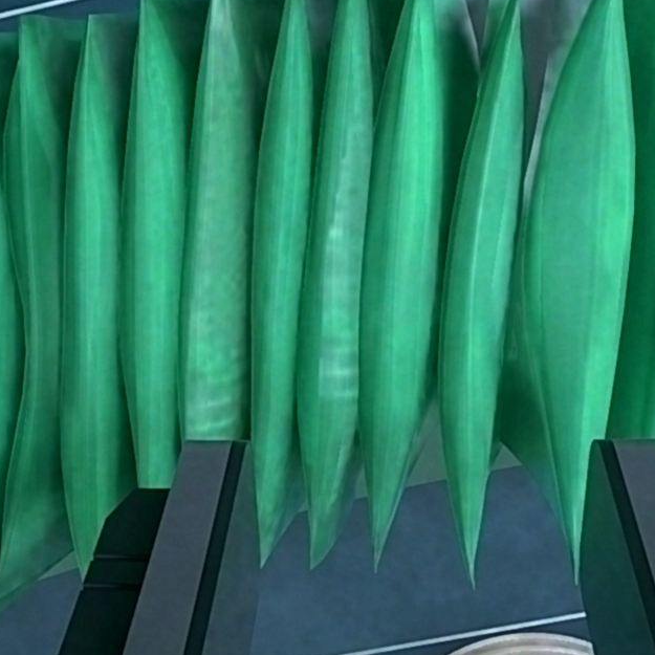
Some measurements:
1. Tell me the distance from the viewpoint to point (x=29, y=368). Reply in plain English.
18.5 cm, roughly.
2. what is distance of point (x=193, y=145) to the camera
Reply in plain English.
It's about 17.6 cm away.
3. Depth-wise, point (x=301, y=173) or point (x=174, y=565): which comes first? Reply in plain English.
Point (x=174, y=565) is nearer the lens.
4. For the log: distance between point (x=29, y=368) and point (x=301, y=173)? Reply in plain English.
About 5.1 cm apart.
